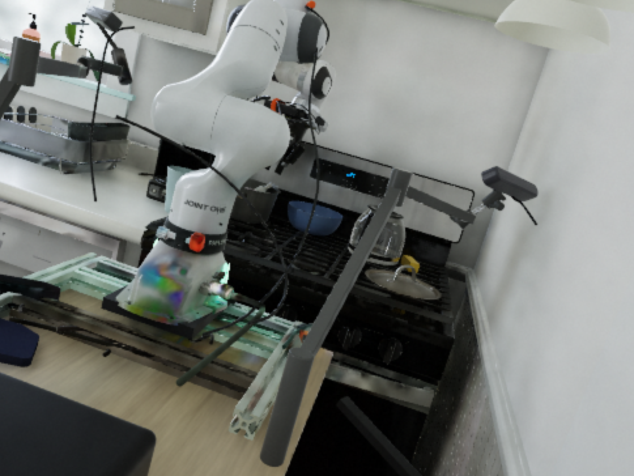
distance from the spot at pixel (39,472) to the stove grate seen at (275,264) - 87 cm.
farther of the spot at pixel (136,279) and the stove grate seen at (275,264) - The stove grate seen at (275,264).
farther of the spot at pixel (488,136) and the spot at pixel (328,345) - The spot at pixel (488,136).
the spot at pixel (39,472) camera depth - 50 cm.
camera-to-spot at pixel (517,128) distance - 183 cm.
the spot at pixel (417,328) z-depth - 129 cm.
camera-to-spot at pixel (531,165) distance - 147 cm.
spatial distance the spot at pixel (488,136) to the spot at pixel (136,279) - 127 cm.
